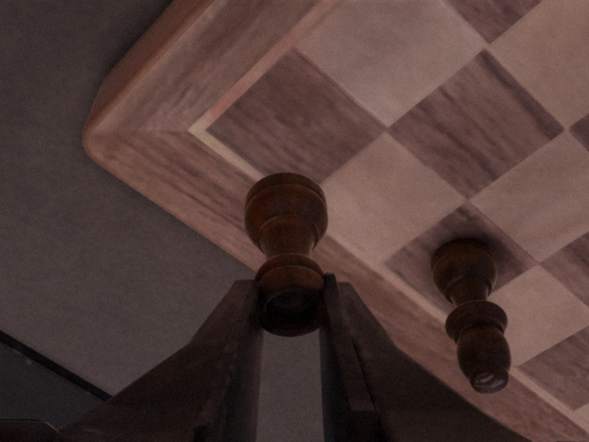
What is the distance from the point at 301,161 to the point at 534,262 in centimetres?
7.1

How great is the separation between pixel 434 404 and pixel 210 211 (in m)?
0.12

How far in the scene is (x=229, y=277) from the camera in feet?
0.83

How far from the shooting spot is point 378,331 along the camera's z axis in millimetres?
115

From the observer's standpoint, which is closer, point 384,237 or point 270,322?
point 270,322

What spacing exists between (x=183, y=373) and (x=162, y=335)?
180 mm

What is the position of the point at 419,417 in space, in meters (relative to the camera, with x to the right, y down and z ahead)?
(0.013, 0.021, 0.084)

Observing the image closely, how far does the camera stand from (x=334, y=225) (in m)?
0.21

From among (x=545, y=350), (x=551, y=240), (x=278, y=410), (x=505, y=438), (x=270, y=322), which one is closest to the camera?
(x=505, y=438)

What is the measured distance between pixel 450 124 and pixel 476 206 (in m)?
0.03

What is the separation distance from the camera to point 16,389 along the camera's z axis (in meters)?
0.28

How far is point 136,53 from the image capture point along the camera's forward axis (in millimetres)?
192

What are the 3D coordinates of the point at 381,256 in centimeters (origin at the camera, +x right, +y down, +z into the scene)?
(2.4, 0.9, 21.3)

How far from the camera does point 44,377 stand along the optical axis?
0.918 feet

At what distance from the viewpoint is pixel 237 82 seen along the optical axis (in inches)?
7.07

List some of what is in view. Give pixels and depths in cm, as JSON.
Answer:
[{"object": "dark chess bishop", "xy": [483, 356], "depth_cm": 18.0}, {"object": "dark chess rook", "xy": [291, 277], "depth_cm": 13.6}]

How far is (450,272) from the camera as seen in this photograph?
20.3cm

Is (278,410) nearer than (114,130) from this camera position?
No
